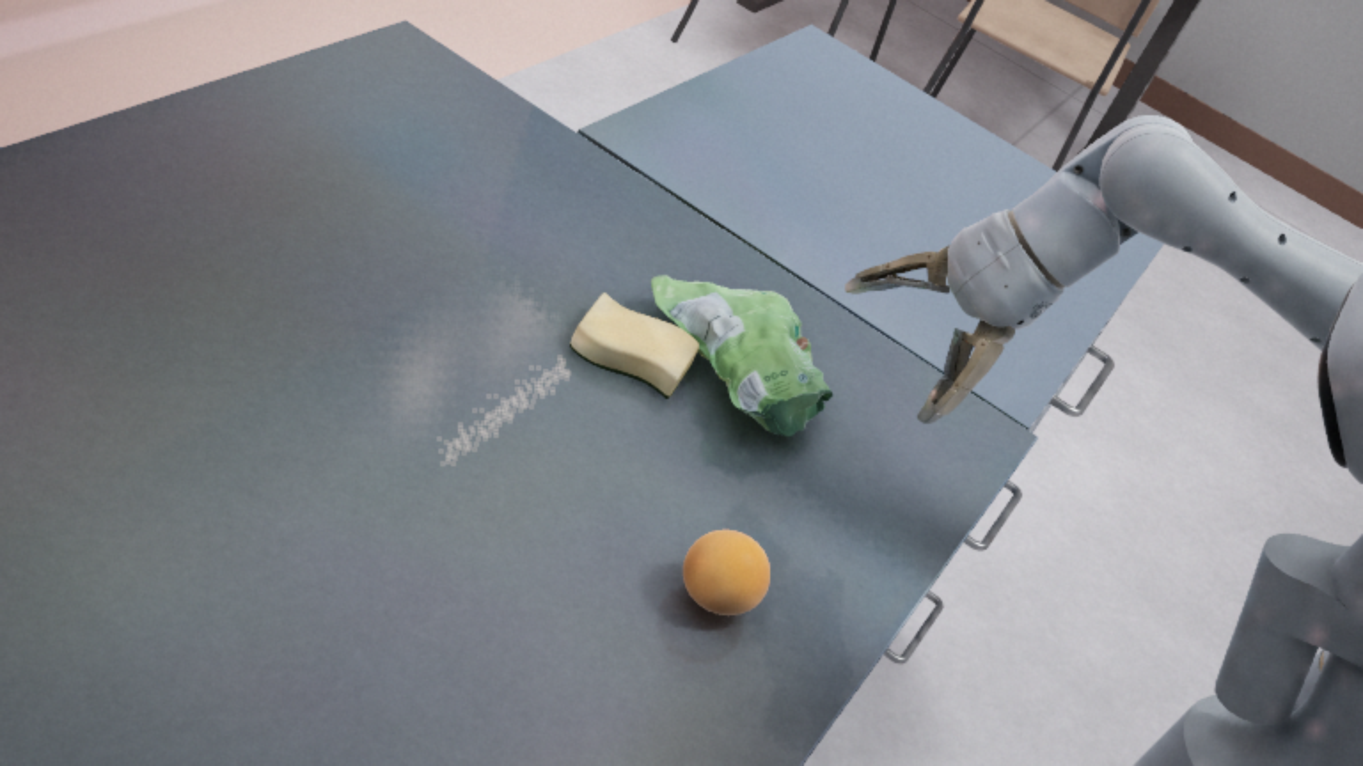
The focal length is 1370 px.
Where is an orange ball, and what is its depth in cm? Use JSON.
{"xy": [716, 557], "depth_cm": 105.1}
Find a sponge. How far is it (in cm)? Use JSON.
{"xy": [641, 360], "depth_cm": 125.9}
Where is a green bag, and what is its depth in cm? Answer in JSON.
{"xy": [767, 376], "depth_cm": 125.5}
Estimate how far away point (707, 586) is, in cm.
105.1
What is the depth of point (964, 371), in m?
1.152
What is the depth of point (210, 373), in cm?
109.9
